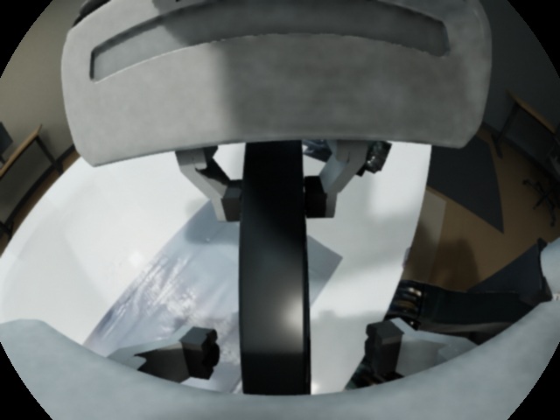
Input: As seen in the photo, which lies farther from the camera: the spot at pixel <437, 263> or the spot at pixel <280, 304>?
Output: the spot at pixel <437, 263>
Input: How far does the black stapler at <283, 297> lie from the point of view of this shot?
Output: approximately 8 centimetres
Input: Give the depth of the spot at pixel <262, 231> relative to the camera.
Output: approximately 9 centimetres
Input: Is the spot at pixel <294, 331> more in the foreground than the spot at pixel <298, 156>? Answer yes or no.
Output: yes
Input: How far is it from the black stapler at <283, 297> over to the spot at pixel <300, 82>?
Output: approximately 8 centimetres
